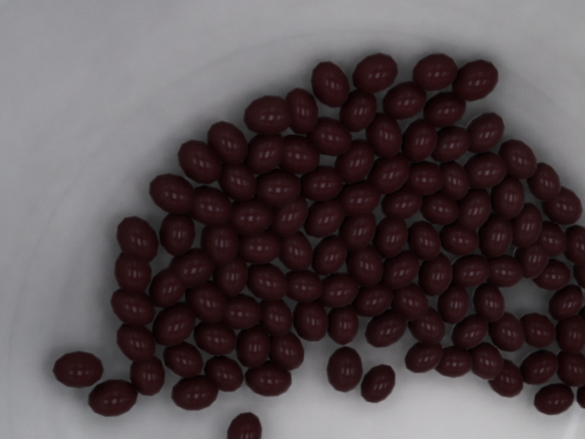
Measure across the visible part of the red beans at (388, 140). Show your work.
Actual span ~ 2.0 cm
Opposite edges: (388, 54), (388, 193)
Apparent span = 193 - 54 = 139 px
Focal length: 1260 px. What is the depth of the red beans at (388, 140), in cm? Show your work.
Distance from the camera = focal length * actual span / apparent span = 1260 * 2.0 / 139 = 18.1 cm
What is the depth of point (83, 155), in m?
0.169
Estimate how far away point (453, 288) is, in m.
0.195
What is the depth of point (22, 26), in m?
0.133
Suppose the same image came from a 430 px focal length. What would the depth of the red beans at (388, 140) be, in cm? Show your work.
Distance from the camera = focal length * actual span / apparent span = 430 * 2.0 / 139 = 6.2 cm
